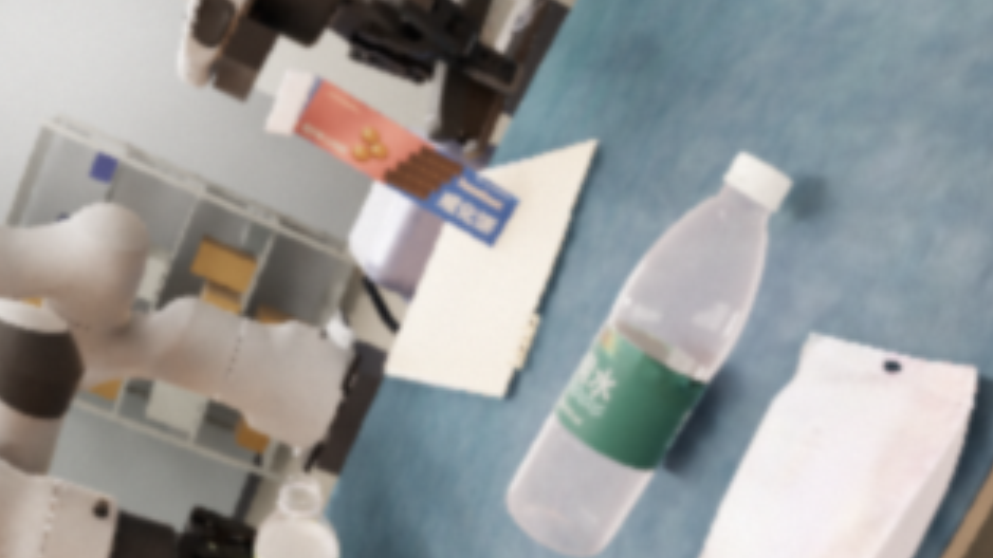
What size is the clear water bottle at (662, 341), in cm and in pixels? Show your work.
Physical size ~ 20.4 cm
Endpoints: (542, 542), (751, 194)
Apparent size = sqrt((751 - 542)**2 + (542 - 194)**2) = 406 px
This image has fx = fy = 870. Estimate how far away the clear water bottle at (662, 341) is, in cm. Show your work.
Depth = focal length * physical size / apparent size = 870 * 20.4 / 406 = 43.7 cm
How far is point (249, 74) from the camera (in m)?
0.455
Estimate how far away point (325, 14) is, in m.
0.475
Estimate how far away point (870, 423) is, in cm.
32.5
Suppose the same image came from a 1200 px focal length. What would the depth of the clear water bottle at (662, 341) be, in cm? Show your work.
Depth = focal length * physical size / apparent size = 1200 * 20.4 / 406 = 60.3 cm
